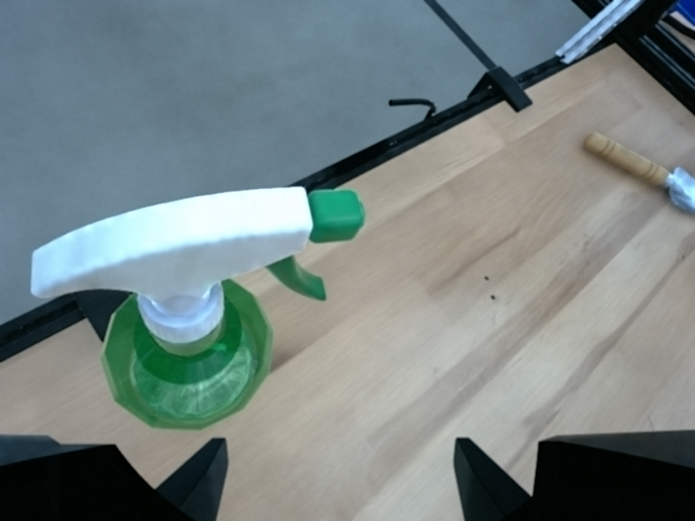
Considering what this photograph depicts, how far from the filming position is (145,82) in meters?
1.413

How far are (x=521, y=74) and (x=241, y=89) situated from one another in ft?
4.109

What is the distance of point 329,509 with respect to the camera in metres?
0.242

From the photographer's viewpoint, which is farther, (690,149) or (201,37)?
(201,37)

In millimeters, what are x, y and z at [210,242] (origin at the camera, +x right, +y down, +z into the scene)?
(-35, -4, 109)

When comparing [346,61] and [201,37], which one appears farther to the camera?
[346,61]

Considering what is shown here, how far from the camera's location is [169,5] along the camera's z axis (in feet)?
5.200

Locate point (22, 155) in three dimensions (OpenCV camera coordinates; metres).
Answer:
(-0.911, -0.295, 1.200)

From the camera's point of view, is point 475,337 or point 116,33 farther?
point 116,33

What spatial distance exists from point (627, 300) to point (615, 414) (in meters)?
0.103

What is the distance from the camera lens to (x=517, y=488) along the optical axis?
9.4 centimetres

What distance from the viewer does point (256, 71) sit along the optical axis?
1563mm

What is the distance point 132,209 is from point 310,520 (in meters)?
1.182

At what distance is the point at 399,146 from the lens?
1.223ft

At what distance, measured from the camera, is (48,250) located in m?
0.115

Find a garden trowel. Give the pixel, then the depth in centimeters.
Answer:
[663,178], 43.1 centimeters

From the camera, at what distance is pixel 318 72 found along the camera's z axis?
1644 millimetres

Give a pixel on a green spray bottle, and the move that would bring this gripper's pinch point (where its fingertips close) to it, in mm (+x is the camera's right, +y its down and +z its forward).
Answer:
(162, 374), offset (-78, -4, 66)

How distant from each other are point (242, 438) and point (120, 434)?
64 millimetres
